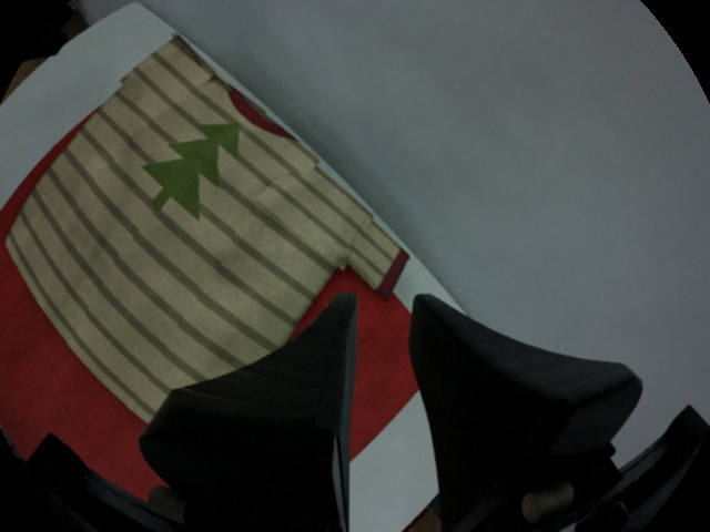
Length of the straight line joining the point at (569, 288) and the point at (350, 183)? [centimeters] Return JSON. -> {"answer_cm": 31.4}
Length of the straight line joining the point at (239, 213) and the point at (534, 263)? [centimeters] Return JSON. -> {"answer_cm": 28.6}
Length of the straight line joining the point at (476, 314) and the point at (78, 269)? [centimeters] Return JSON. -> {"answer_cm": 49.8}
How far into the scene is the point at (350, 183), counting from the camera? [centimeters] Return JSON. -> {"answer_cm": 37.3}
Say which is nearer to the lens: the point at (541, 289) or the point at (78, 269). Return JSON. -> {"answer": "point at (78, 269)"}
Camera-to-point at (476, 314) range? [centimeters] Return JSON. -> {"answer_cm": 39.4}
